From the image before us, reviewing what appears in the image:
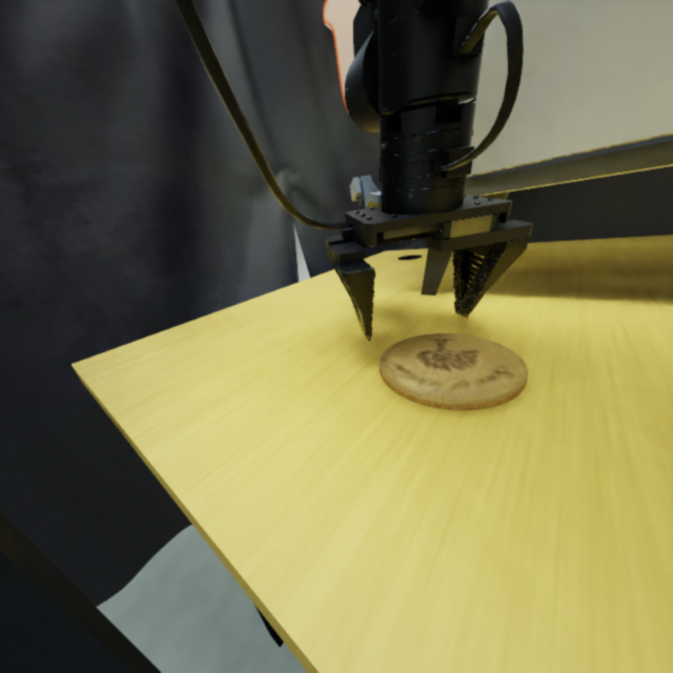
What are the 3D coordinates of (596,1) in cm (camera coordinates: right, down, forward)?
(18.7, -24.0, 19.1)

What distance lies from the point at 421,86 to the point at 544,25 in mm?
180

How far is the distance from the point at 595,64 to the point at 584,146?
5.3 cm

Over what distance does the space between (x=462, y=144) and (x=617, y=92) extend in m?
0.16

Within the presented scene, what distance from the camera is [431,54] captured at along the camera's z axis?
13.2cm

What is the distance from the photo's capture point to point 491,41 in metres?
0.23

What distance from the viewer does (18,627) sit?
0.15 meters

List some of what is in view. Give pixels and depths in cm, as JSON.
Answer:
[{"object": "round cork coaster", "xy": [459, 376], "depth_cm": 18.2}]

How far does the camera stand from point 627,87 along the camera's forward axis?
0.644 ft

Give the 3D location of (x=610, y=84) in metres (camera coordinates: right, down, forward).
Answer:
(0.207, -0.190, 0.200)

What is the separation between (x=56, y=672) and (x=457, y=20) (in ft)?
1.41

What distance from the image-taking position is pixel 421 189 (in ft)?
0.54

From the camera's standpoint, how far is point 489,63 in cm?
23.8

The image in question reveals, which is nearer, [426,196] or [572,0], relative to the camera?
[426,196]

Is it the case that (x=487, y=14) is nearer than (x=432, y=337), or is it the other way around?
(x=487, y=14)

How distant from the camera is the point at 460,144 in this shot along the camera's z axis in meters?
0.15

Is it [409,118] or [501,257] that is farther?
[501,257]

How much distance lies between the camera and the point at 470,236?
0.586 feet
